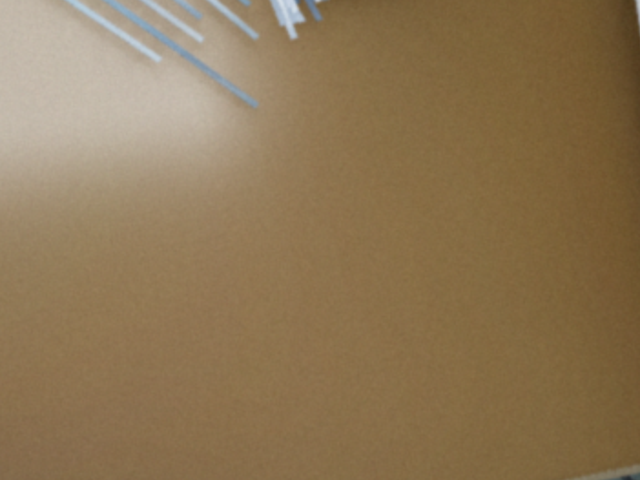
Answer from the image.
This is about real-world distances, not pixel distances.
How long would a straight line from point (252, 101) to point (150, 26) be? No need to be exact. Reply in plain English.
A straight line from point (252, 101) to point (150, 26) would be 1 in long.
Distance of point (252, 101) from the lens? No need to be exact. Reply in plain English.
Seen from the camera, point (252, 101) lies at a depth of 10 in.
What is the distance between the camera and point (281, 15)? No need to be exact. Reply in plain English.
Looking through the camera, point (281, 15) is about 11 in away.
What's the depth to point (150, 26)? No need to be exact. Reply in plain English.
Seen from the camera, point (150, 26) lies at a depth of 10 in.
Need depth of point (232, 15) from the camera. No need to be exact. Reply in plain English.
Point (232, 15) has a depth from the camera of 10 in.
What's the camera depth reading for point (148, 30)? No need to be exact. Reply in plain English.
In this image, the depth of point (148, 30) is roughly 10 in.
